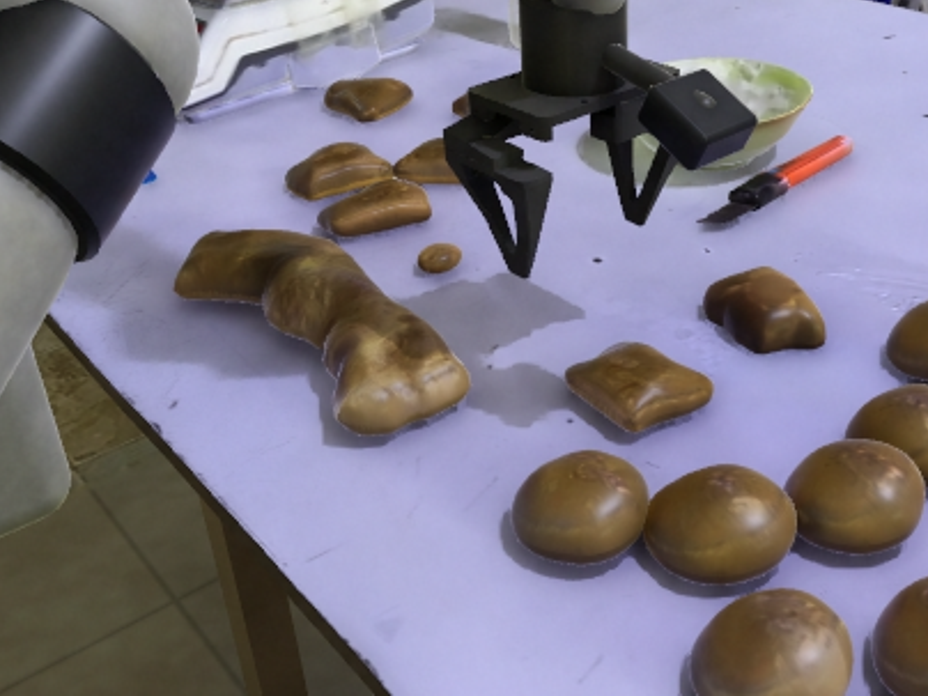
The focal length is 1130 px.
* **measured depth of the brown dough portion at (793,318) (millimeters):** 670
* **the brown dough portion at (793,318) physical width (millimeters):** 70
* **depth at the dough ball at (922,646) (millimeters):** 442
